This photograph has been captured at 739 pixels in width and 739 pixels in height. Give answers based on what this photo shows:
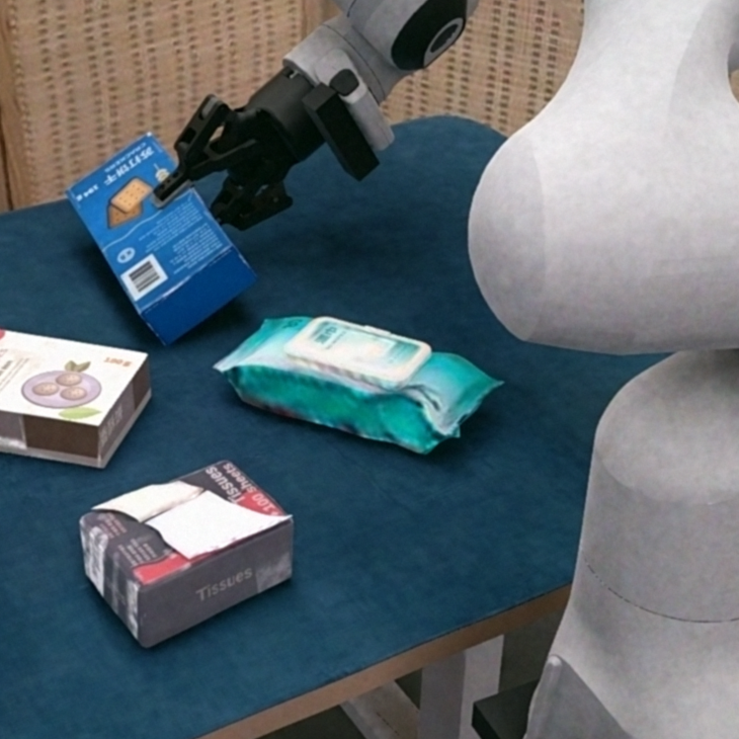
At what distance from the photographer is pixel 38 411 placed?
3.403 feet

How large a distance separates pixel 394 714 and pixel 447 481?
807mm

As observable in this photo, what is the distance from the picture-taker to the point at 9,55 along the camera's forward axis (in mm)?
1693

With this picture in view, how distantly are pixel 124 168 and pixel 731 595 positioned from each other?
778 millimetres

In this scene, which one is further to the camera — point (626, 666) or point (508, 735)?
point (508, 735)

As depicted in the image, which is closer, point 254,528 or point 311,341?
point 254,528

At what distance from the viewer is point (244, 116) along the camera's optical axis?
123.3cm

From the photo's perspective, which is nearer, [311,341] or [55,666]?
[55,666]

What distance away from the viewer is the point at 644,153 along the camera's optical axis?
59.2 cm

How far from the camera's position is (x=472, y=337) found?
1219mm

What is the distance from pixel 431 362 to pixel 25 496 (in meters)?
0.320

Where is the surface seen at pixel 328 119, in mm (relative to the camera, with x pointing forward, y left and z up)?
(1199, 35, 212)

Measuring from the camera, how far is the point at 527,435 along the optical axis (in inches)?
43.26

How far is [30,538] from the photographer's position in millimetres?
980

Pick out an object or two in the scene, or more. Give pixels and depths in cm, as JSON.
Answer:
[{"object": "blue cookie box", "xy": [188, 271], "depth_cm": 116.7}, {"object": "teal wet wipes pack", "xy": [417, 410], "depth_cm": 105.8}]

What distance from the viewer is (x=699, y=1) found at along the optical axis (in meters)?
0.618

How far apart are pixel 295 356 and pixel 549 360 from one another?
0.764ft

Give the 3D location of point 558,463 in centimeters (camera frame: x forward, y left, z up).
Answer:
(107.0, -14.3, -7.1)
